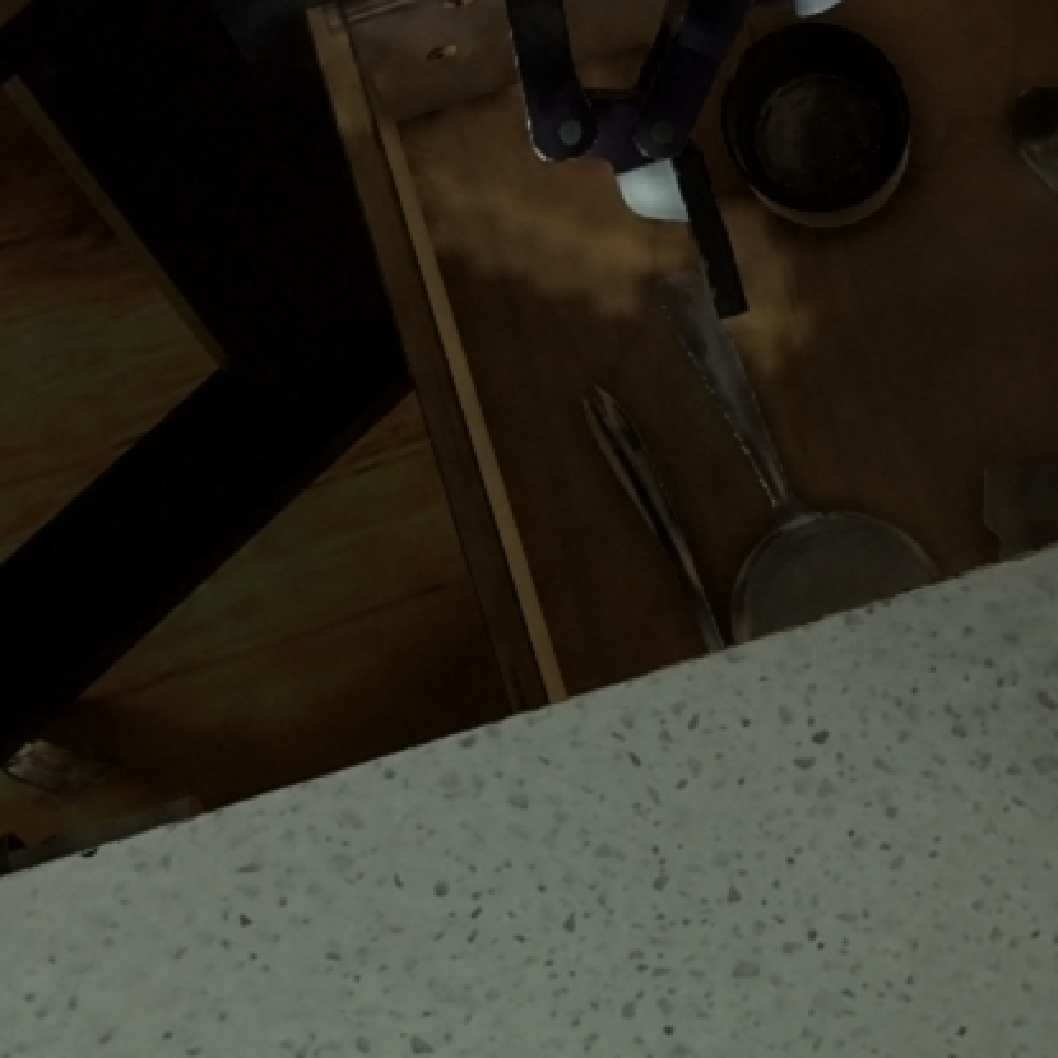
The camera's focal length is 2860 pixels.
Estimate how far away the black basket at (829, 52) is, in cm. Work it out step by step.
Actual span ~ 7.0 cm
Opposite edges: (815, 22), (815, 226)
Span in the image = 226 - 22 = 204 px
Depth = focal length * actual span / span in the image = 2860 * 7.0 / 204 = 98.1 cm
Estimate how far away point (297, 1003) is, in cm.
62.7
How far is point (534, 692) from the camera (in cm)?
86.5
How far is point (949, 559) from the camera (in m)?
0.951
